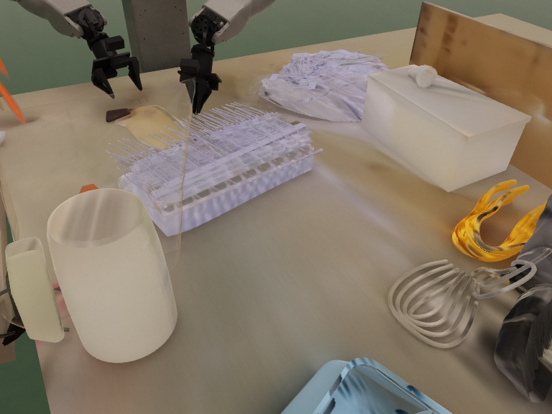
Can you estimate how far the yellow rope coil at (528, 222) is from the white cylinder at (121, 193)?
77.8 cm
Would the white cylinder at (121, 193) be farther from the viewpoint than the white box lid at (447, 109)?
no
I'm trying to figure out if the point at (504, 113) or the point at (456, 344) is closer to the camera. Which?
the point at (456, 344)
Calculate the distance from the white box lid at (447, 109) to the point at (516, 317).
50.2 cm
